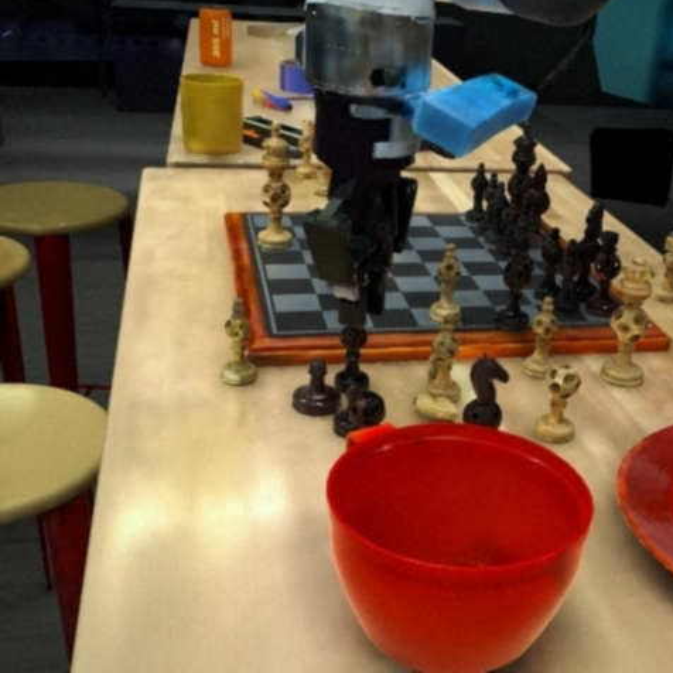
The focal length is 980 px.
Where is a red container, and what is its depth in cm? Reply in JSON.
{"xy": [465, 563], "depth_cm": 58.2}
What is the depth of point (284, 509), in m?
0.618
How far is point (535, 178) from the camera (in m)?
1.055
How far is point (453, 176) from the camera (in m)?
1.407
